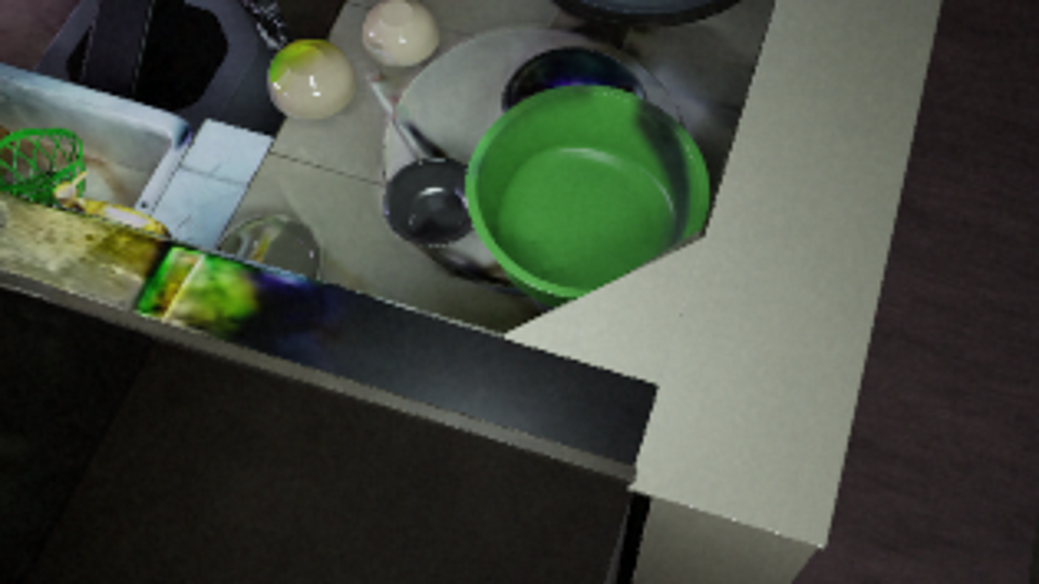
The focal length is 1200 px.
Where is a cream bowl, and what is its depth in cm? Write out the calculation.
Location: (417, 37)
Edges: (362, 31), (438, 31)
Size in pixels = 438 - 362 = 76 px
Real size ≈ 13.4 cm
Distance = focal length · real size / size in pixels = 1200 · 13.4 / 76 = 211.6 cm
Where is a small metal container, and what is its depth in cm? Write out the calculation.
Location: (437, 212)
Edges: (428, 158), (428, 247)
Size in pixels = 247 - 158 = 89 px
Real size ≈ 14.9 cm
Distance = focal length · real size / size in pixels = 1200 · 14.9 / 89 = 200.9 cm
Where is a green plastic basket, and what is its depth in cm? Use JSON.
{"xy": [41, 196], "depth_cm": 189.4}
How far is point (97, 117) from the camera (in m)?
2.122
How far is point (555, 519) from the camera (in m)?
1.475
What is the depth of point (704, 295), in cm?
161.9
